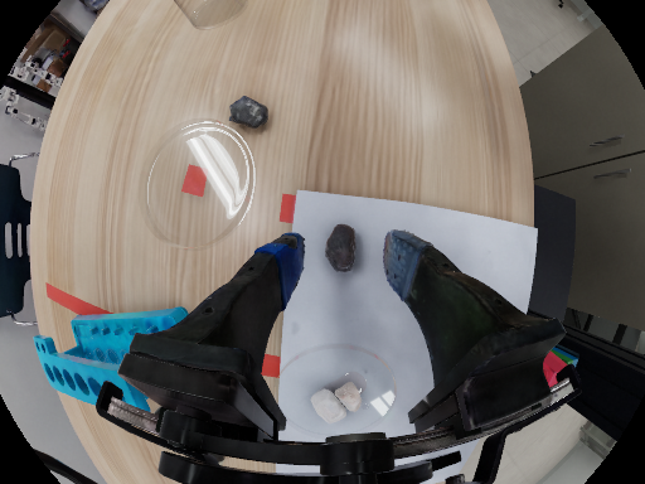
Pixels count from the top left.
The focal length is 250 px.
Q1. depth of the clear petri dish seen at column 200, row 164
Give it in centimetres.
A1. 15.8 centimetres

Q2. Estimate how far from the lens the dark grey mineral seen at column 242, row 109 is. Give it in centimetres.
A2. 14.5 centimetres

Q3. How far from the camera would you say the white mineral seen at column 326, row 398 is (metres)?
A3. 0.147 metres

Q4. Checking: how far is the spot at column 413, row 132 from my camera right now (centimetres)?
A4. 15.9 centimetres

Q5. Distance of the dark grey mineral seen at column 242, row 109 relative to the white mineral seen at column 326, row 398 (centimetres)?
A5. 20.8 centimetres

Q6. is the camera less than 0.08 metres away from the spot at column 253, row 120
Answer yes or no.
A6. No

